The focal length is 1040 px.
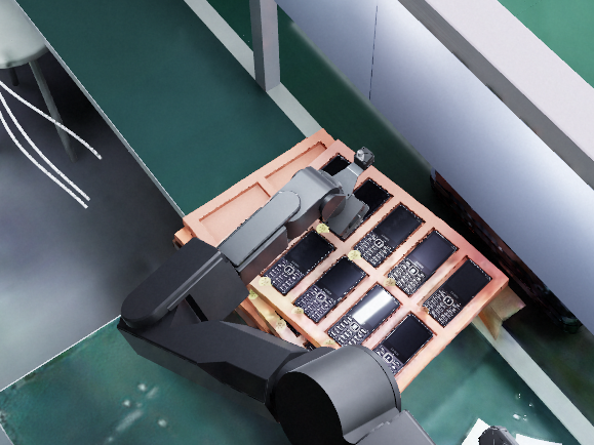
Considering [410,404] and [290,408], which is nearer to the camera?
[290,408]

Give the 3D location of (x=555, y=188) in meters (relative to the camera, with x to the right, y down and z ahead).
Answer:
(0.289, -0.038, 1.159)

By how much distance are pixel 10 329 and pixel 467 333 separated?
1.340m

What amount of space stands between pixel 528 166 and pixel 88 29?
1320 millimetres

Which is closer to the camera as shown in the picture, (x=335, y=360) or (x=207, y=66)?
(x=335, y=360)

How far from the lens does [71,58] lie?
2201mm

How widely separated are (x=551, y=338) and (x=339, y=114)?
0.623m

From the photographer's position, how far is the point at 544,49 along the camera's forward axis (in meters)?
1.012

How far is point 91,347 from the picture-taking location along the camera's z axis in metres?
2.206

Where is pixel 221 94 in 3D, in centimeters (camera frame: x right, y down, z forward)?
(-15.6, -26.2, 215.0)

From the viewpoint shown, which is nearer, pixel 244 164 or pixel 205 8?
pixel 244 164

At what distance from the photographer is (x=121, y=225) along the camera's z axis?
2865mm

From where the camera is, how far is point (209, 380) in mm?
1401

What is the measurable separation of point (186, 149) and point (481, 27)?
3.713 feet

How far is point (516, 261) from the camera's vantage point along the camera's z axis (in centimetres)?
187.3

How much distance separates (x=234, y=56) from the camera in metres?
2.198

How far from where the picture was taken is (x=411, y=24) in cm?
123.3
